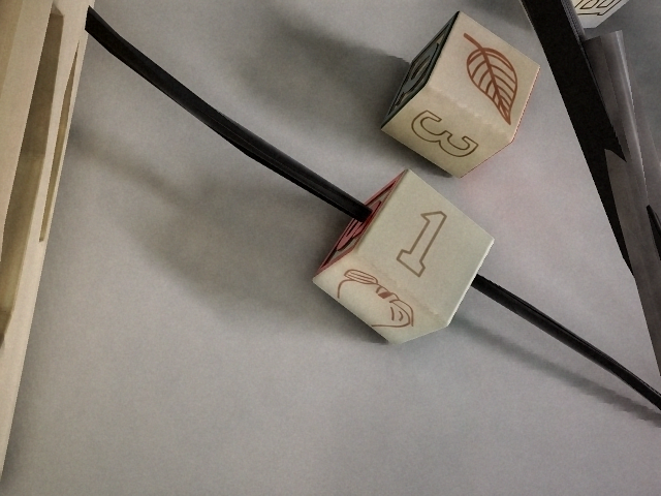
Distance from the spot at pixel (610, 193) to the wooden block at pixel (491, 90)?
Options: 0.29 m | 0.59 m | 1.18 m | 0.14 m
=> 0.14 m
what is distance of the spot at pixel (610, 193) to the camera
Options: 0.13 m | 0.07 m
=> 0.07 m
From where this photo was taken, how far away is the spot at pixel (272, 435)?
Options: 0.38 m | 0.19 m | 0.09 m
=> 0.19 m
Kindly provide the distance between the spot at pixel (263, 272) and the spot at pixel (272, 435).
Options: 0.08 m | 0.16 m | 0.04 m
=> 0.04 m
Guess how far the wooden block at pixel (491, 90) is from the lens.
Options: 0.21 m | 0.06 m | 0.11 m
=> 0.21 m
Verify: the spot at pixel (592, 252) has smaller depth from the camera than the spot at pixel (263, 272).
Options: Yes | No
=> No
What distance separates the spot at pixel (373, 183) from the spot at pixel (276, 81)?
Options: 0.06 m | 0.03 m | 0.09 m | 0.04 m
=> 0.04 m
